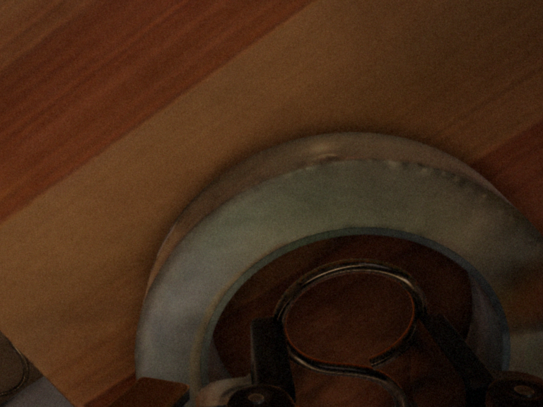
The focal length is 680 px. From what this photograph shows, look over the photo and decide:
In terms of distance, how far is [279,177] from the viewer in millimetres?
157

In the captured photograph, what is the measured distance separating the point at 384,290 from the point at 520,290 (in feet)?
0.130

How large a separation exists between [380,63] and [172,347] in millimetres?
90

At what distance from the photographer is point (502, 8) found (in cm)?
16.9

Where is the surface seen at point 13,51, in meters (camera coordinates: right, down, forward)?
(-0.065, -0.038, 0.168)

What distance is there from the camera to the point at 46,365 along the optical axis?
0.662ft

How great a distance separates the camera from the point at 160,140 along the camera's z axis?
0.178 meters

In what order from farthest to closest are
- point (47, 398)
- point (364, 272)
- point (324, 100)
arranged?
point (47, 398) → point (324, 100) → point (364, 272)

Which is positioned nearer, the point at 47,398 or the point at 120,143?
the point at 120,143

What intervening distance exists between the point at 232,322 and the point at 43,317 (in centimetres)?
5.5

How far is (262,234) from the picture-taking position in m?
0.162

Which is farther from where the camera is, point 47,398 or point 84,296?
point 47,398

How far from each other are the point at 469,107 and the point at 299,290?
6.7 centimetres

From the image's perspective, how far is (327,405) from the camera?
21.1 cm

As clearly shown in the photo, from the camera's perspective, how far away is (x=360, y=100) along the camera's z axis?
0.176 m

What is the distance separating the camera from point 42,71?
0.170 m

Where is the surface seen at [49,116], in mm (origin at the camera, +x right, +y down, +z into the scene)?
(-57, -23, 174)
